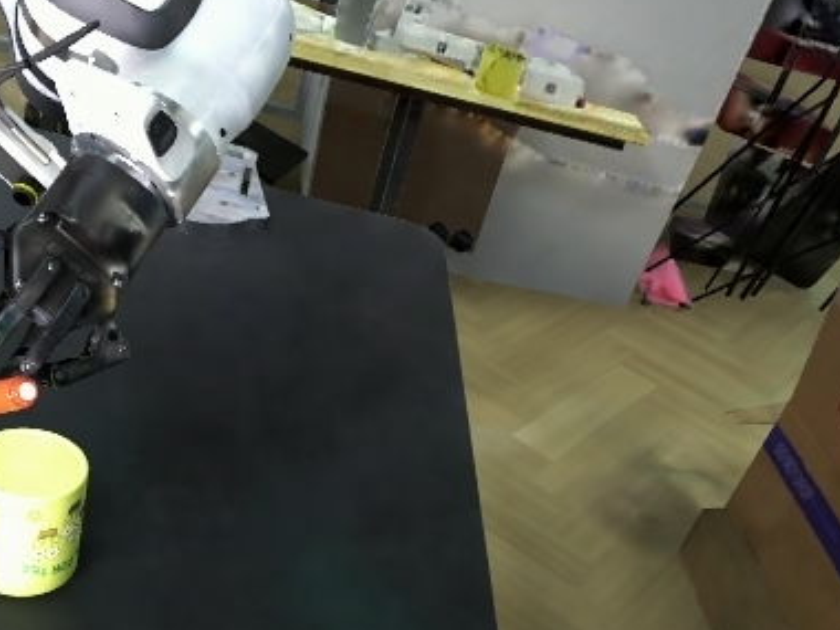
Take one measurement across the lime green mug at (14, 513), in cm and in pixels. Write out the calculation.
Physical size: about 12.3 cm
Edges: (0, 592), (30, 429)
Size in pixels = sqrt((30 - 0)^2 + (592 - 429)^2) = 166 px
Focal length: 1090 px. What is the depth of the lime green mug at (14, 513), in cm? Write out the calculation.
Distance from the camera = focal length * physical size / size in pixels = 1090 * 12.3 / 166 = 80.8 cm
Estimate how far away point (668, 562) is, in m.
2.319
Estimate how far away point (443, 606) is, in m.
0.924
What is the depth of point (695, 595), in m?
2.236
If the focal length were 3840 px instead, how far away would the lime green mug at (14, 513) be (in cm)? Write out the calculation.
Distance from the camera = focal length * physical size / size in pixels = 3840 * 12.3 / 166 = 284.5 cm
